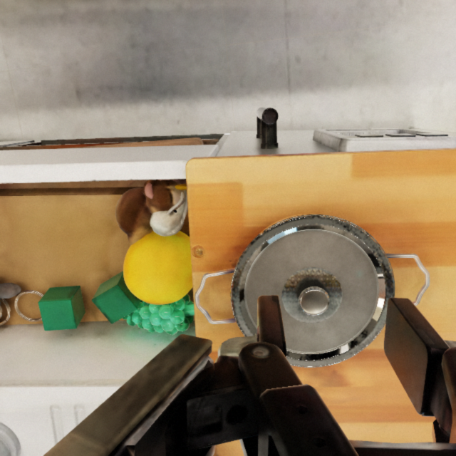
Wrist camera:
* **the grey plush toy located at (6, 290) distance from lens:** 41.0 cm.
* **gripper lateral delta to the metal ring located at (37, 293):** Left: 22.5 cm.
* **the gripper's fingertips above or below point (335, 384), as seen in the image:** Above.
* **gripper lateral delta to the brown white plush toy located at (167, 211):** Left: 9.0 cm.
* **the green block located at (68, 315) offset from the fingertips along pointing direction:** 21.0 cm.
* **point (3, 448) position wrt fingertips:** Left: 20.9 cm, then down: 17.2 cm, then forward: 12.3 cm.
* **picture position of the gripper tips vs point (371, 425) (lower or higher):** Higher.
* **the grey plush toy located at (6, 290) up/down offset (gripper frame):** Down: 8.8 cm.
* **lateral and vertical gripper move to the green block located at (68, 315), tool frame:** Left: 18.8 cm, then down: 10.8 cm.
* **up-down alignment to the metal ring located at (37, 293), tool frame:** Down: 9.7 cm.
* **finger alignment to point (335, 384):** Right: 3.4 cm, then down: 12.2 cm.
